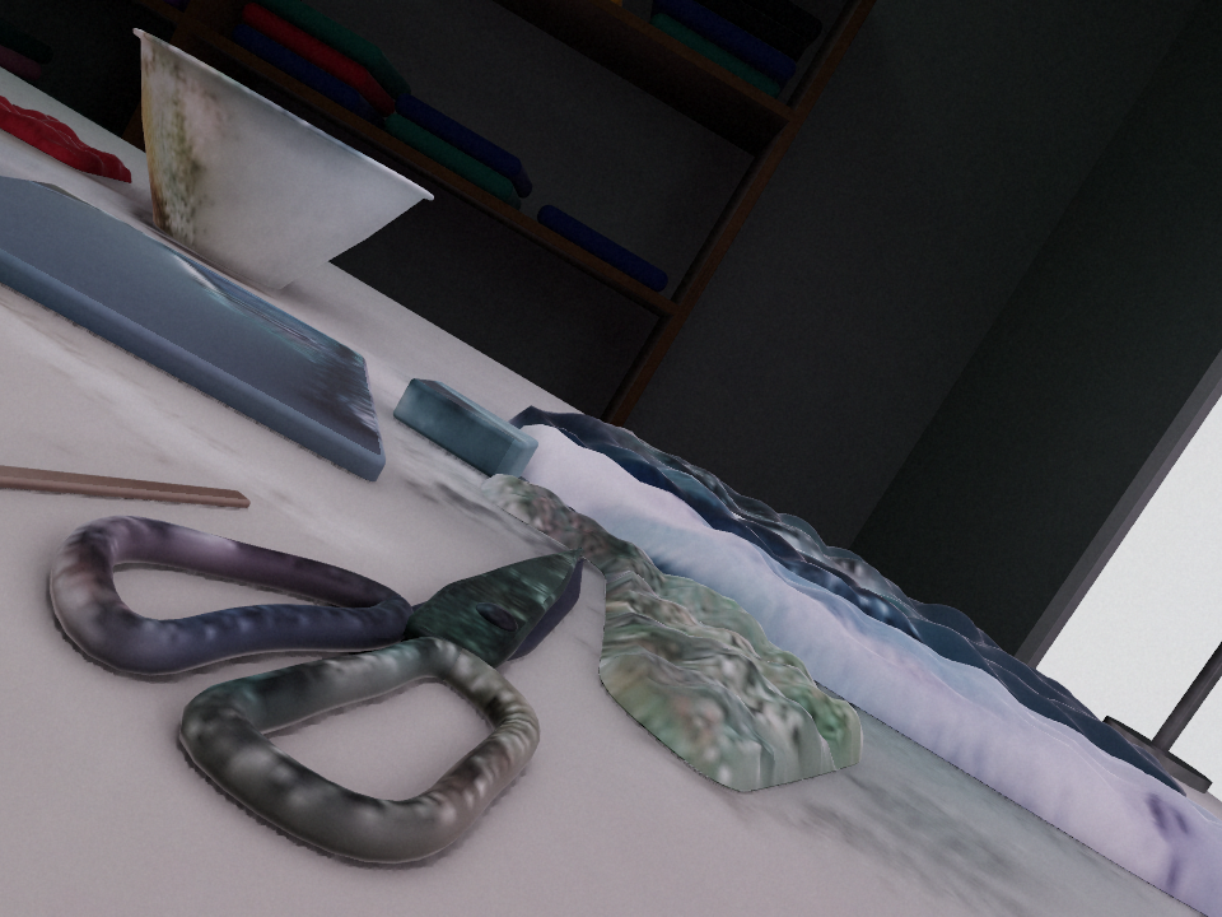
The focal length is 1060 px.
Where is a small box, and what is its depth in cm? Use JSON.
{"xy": [486, 442], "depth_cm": 48.9}
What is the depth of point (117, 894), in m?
0.12
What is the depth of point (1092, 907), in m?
0.37
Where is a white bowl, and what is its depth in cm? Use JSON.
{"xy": [298, 205], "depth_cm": 63.3}
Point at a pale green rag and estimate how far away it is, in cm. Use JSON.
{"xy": [761, 708], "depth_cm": 31.9}
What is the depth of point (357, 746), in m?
0.19
